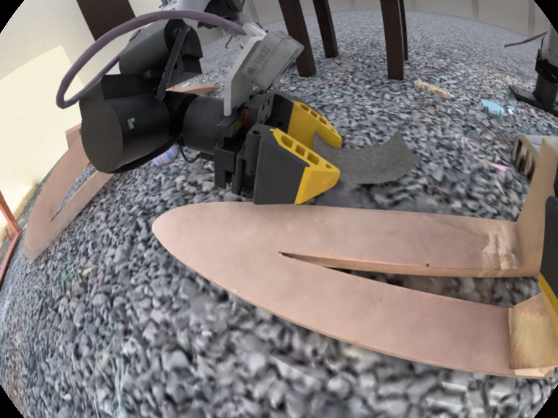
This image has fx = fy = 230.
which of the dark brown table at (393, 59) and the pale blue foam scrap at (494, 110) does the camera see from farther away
The dark brown table.
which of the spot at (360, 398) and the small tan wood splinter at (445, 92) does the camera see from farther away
The small tan wood splinter at (445, 92).
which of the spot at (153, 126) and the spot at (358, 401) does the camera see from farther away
The spot at (153, 126).
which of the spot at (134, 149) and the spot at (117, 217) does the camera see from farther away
The spot at (117, 217).
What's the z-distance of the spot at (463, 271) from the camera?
Around 0.129 metres.
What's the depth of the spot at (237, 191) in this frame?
Around 0.189 metres.
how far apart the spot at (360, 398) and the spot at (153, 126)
Around 0.248 metres.
